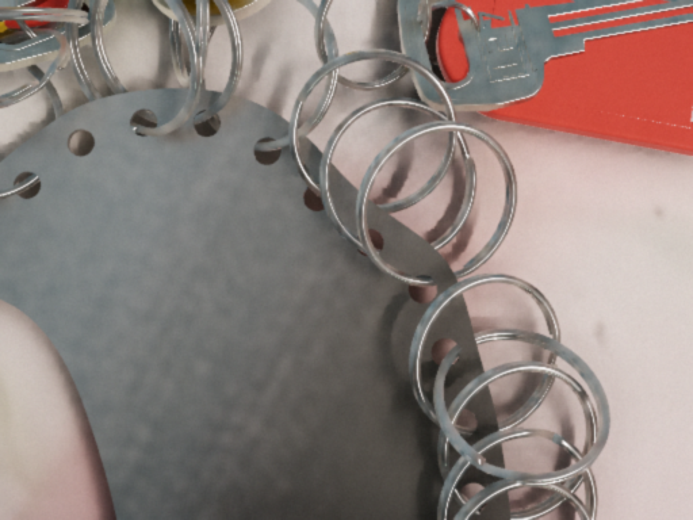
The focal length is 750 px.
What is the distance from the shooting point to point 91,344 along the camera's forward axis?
10.3 centimetres

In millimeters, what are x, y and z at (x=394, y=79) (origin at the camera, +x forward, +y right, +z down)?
(106, 7, -26)

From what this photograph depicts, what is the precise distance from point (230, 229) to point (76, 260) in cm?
2.2

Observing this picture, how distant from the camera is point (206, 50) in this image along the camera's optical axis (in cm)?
9.5

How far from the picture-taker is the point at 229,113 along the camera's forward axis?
0.104 m

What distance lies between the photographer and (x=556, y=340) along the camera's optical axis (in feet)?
0.336

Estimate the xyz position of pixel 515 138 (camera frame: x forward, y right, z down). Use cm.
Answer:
(10.9, 2.5, -1.8)

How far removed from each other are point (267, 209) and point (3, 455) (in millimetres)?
52

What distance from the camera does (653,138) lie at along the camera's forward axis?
0.336ft

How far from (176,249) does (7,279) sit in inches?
0.95

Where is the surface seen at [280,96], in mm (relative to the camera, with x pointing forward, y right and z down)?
(110, -10, -24)

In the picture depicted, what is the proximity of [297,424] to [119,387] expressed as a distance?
0.081 feet

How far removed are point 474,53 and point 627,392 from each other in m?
0.052

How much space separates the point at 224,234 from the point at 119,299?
0.67 inches

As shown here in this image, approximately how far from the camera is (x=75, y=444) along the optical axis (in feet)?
0.349

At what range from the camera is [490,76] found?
0.338 feet

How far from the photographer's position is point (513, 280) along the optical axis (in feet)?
0.322

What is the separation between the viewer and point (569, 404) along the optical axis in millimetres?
106
